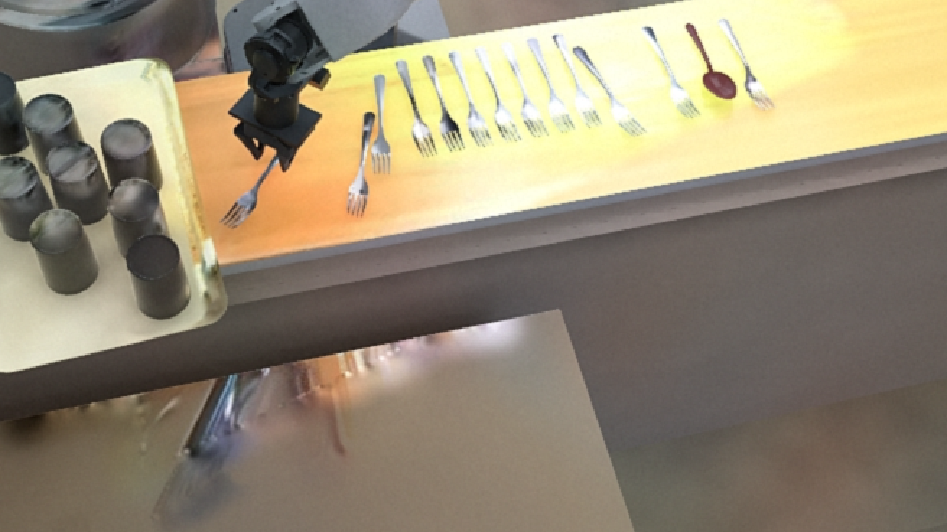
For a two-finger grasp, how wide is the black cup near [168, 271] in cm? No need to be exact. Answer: 7
